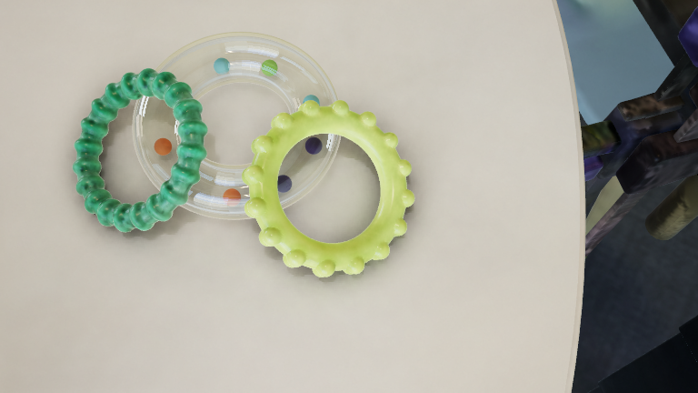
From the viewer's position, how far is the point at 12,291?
288mm

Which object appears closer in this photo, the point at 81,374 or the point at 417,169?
the point at 81,374

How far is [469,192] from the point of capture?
310 millimetres

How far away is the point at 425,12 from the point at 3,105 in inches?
7.41

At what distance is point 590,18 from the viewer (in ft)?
3.68

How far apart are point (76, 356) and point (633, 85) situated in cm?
96.0

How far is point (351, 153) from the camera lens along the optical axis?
1.039ft

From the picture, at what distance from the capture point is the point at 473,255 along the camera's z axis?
0.30 meters

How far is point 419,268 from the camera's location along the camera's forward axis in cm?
29.6

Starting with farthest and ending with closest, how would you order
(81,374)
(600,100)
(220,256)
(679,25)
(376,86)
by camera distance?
(600,100)
(679,25)
(376,86)
(220,256)
(81,374)

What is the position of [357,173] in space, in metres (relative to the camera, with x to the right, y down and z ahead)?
(0.004, -0.009, 0.313)

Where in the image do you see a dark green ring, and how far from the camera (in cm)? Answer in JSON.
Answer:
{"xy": [90, 143], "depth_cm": 30.2}

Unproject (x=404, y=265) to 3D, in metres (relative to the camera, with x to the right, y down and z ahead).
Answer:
(0.022, 0.027, 0.296)

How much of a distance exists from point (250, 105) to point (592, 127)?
0.711 ft

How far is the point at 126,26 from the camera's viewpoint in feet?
1.12

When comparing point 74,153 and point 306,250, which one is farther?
point 74,153

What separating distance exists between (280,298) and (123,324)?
0.06m

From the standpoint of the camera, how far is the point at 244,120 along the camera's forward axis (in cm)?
32.2
